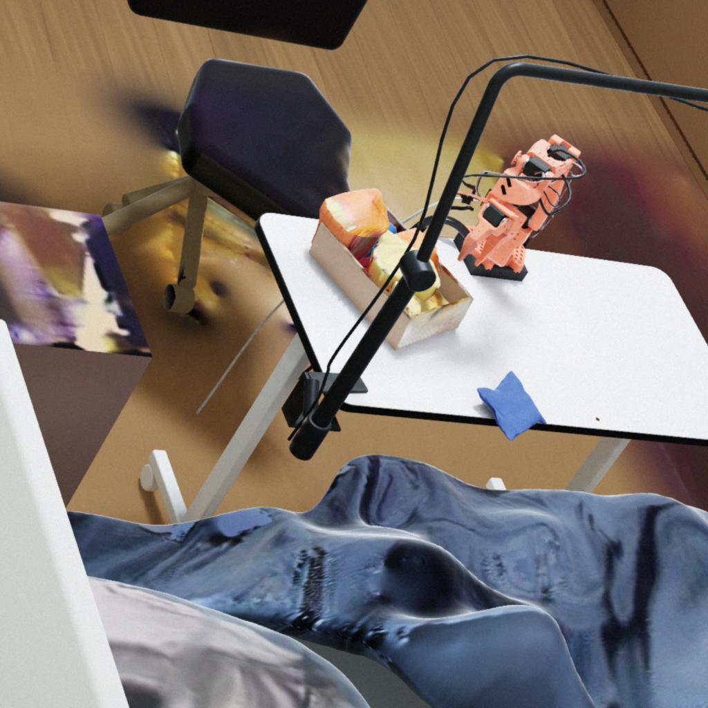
Question: How much distance separates the camera from the orange bag near (362,215)? Round it. Say it as you would aloud.
Answer: Three hundred eighty-four centimetres.

Question: Does the blue bag near (510,420) lie beyond 760 centimetres of the camera? Answer yes or no.
Answer: No.

Question: Give me the direct distance from the blue bag near (510,420) to the orange bag near (362,215). Round it. Say it as you would aloud.
Answer: Thirty-seven centimetres.

